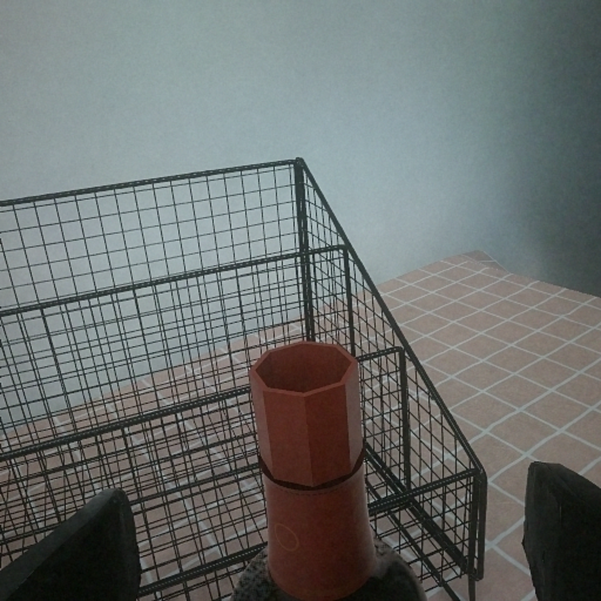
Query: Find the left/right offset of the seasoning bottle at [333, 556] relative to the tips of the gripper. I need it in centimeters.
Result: I'd say 0.2 cm right.
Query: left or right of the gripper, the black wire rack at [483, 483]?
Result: Hmm, right.
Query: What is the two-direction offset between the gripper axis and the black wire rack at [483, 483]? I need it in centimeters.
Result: Move the gripper 7.9 cm right and 9.0 cm down.
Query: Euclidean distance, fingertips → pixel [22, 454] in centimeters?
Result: The gap is 20.3 cm.
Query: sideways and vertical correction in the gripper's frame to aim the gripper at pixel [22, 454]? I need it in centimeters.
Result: In the gripper frame, pointing the fingers straight at pixel [22, 454] calls for a shift of 13.6 cm left and 6.9 cm down.
